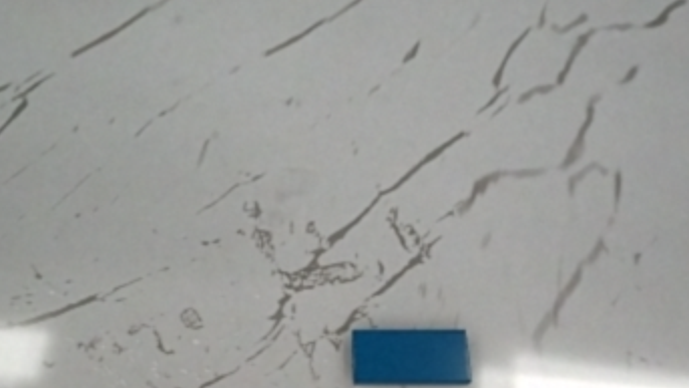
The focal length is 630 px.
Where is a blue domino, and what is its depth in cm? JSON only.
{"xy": [398, 366], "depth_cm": 23.5}
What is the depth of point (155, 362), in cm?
24.3
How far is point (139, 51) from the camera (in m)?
0.321
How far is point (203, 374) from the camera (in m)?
0.240
